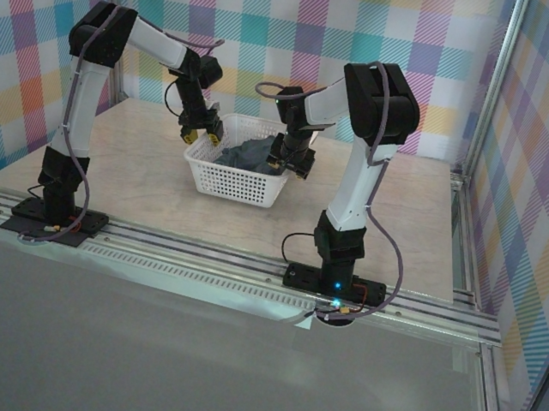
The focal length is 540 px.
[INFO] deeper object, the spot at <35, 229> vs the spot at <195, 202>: the spot at <195, 202>
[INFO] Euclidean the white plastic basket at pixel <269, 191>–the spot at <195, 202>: 0.19 meters
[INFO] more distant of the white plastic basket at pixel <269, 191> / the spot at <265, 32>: the spot at <265, 32>
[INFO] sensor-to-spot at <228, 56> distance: 1.73 meters
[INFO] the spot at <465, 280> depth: 1.23 meters
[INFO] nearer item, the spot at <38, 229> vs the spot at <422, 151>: the spot at <38, 229>
